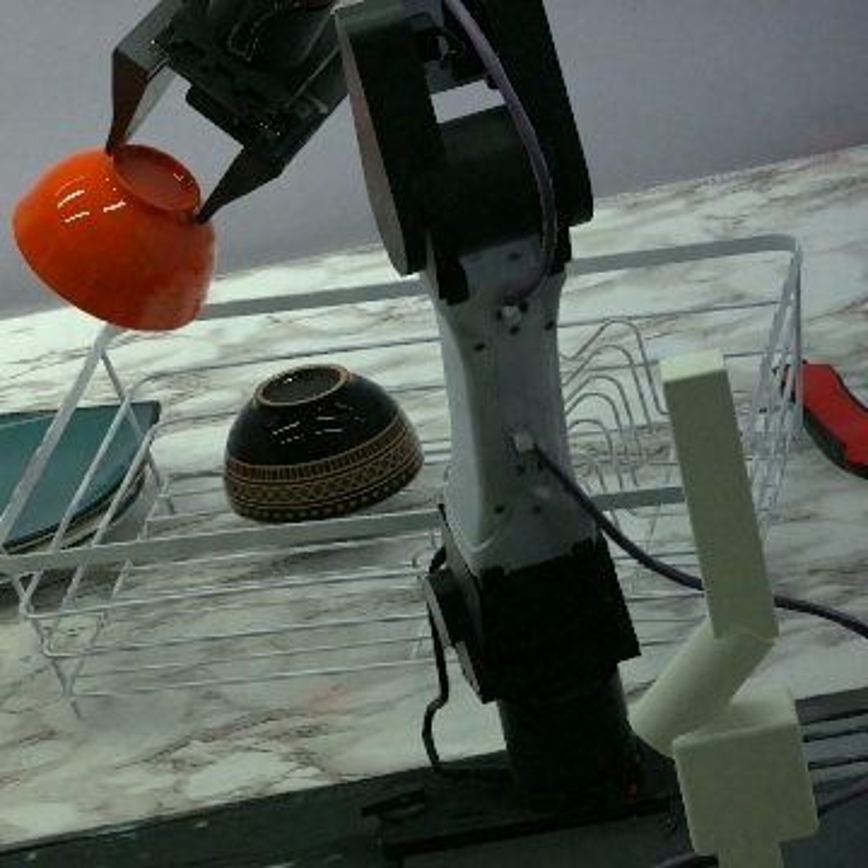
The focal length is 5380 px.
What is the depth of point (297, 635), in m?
2.90
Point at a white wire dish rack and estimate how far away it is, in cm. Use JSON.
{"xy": [425, 519], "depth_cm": 273.0}
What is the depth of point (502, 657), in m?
2.63
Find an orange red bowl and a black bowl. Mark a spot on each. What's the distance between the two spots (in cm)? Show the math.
Orange red bowl: pixel (143, 196), depth ≈ 279.2 cm
Black bowl: pixel (353, 461), depth ≈ 294.4 cm
Gap across the image ≈ 18.1 cm
Depth gap = 294.4 − 279.2 = 15.2 cm
Distance = √(gap across the image² + depth gap²) = √(18.1² + 15.2²) = 23.6 cm
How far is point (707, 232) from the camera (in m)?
3.27
